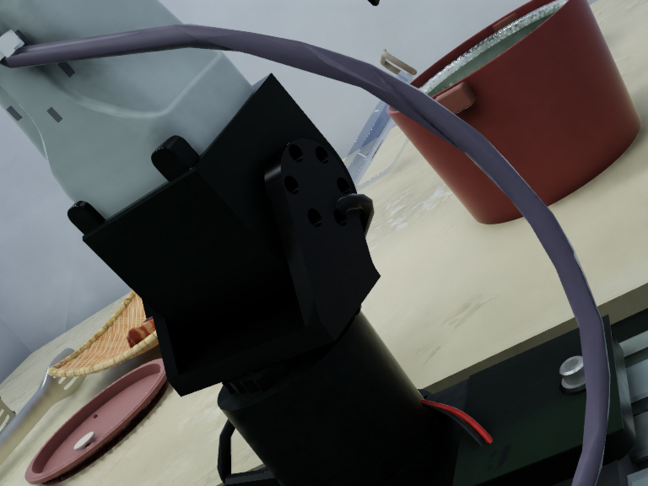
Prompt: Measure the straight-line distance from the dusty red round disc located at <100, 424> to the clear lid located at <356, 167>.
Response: Around 32.4 centimeters

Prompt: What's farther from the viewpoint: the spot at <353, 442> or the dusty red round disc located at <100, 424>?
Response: The dusty red round disc located at <100, 424>

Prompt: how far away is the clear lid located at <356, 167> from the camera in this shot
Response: Around 79.0 centimeters

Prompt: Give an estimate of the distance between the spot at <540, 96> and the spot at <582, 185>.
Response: Around 6.1 centimeters

